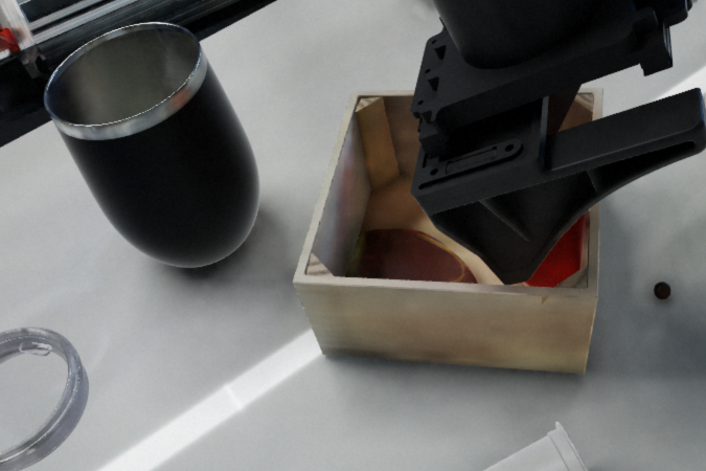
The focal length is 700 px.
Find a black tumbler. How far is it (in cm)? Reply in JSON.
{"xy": [157, 99], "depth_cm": 39.3}
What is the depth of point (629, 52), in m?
0.22
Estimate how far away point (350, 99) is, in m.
0.38
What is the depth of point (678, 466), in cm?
30.3
